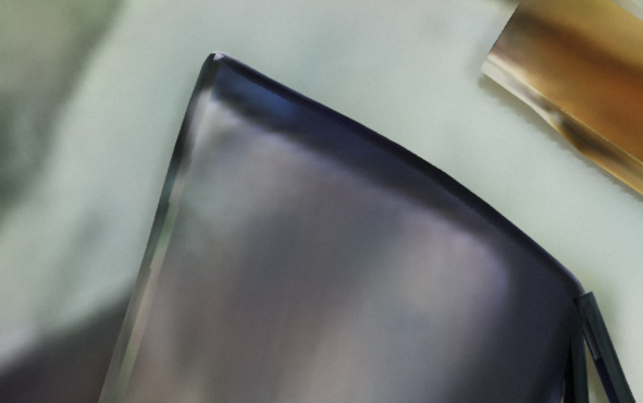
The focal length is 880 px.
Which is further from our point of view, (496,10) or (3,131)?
(496,10)

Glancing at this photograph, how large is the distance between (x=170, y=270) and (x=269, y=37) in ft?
0.219

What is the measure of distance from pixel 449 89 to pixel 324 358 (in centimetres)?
7.1

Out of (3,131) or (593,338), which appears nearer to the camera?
(593,338)

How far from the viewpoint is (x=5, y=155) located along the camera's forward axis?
0.171 m

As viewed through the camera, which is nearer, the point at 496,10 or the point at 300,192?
the point at 300,192

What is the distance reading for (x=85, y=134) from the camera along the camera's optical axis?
17.4 cm

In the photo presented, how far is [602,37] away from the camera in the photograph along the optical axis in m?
0.183

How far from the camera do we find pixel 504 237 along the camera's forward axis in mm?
154

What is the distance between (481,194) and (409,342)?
40 mm

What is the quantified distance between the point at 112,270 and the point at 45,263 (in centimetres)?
1.3

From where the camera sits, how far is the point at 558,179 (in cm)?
17.4

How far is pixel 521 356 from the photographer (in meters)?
0.143

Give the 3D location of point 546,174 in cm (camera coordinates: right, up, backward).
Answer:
(4.4, 0.5, -17.4)

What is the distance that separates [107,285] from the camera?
15.4 centimetres

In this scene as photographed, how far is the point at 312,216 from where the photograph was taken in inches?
6.03

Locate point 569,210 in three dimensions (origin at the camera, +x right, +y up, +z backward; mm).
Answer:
(47, -2, -170)
